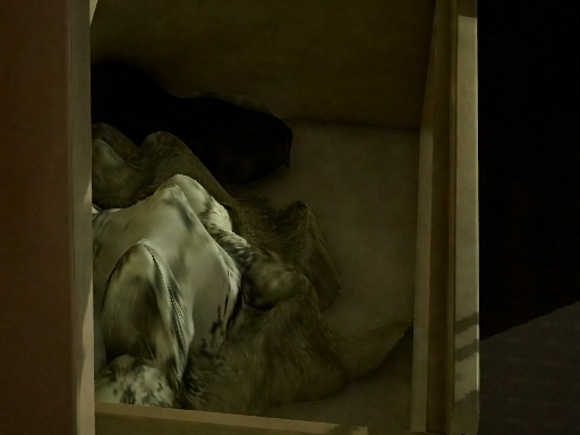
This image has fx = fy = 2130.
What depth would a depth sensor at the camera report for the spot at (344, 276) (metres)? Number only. 1.71
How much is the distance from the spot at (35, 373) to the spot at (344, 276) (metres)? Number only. 0.55
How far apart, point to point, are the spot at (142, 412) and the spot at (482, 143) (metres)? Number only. 0.73
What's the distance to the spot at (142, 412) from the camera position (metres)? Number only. 1.35
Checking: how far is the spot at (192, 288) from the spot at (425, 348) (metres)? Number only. 0.20
